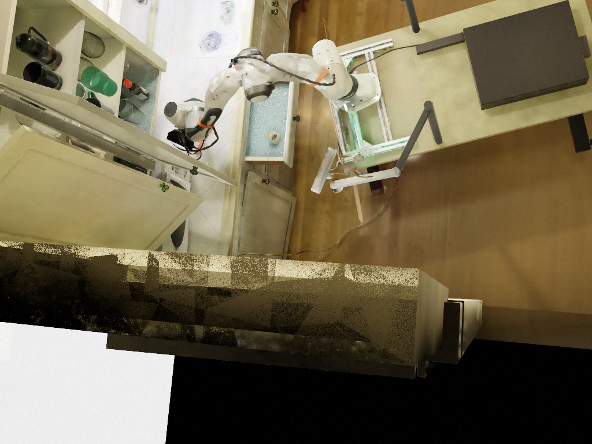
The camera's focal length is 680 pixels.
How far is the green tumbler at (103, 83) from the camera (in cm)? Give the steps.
True size ≈ 15.1 cm
Opposite edges: (82, 72), (116, 91)
Size in the image = √((116 - 82)² + (91 - 72)²) = 39 px
Depth = focal length × true size / size in the image = 680 × 15.1 / 39 = 263.3 cm
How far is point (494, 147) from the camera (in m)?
3.78
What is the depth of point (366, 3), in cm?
410.4
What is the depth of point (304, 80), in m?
2.72
